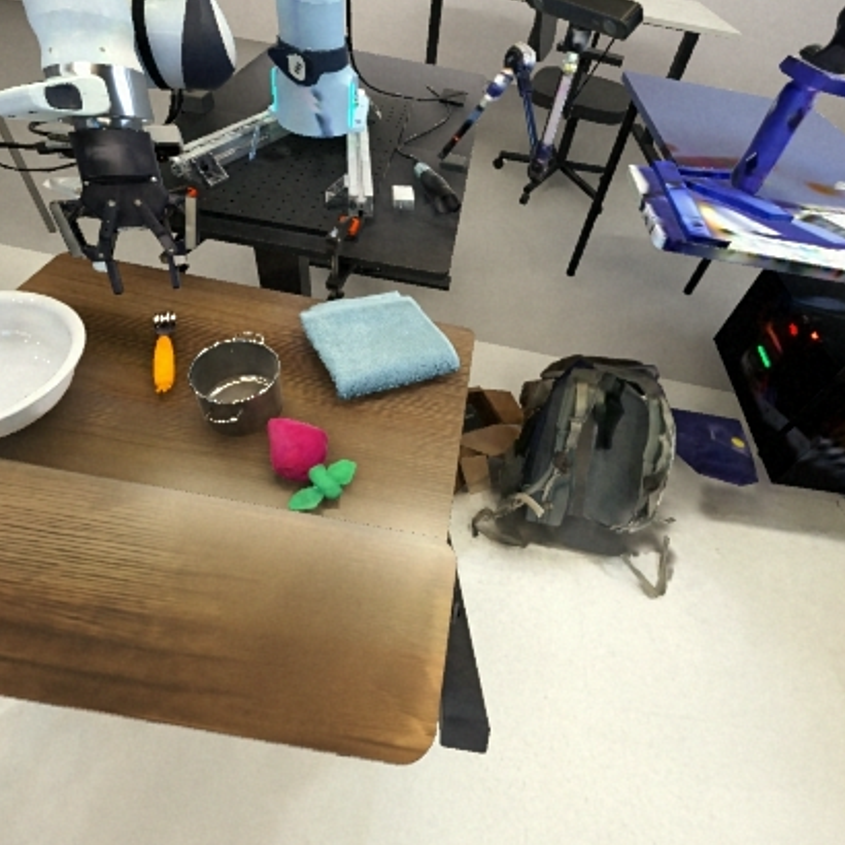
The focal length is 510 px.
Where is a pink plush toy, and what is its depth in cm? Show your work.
Position in the image: (293, 440)
Edge pixels: (296, 420), (326, 496)
Apparent size = √((326 − 296)² + (496 − 420)²) = 82 px
Actual size ≈ 9.3 cm
Depth = focal length × actual size ÷ apparent size = 510 × 9.3 ÷ 82 = 57.8 cm
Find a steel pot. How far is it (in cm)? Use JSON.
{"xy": [229, 409], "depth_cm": 54.4}
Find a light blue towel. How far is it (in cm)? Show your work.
Position in the image: (394, 332)
Edge pixels: (319, 355), (434, 325)
Apparent size = √((434 − 319)² + (355 − 325)²) = 119 px
Actual size ≈ 16.8 cm
Depth = focal length × actual size ÷ apparent size = 510 × 16.8 ÷ 119 = 72.0 cm
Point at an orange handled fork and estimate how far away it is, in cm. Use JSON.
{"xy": [165, 378], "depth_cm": 59.9}
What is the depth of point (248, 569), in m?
0.362
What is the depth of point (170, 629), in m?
0.331
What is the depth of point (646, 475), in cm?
112.1
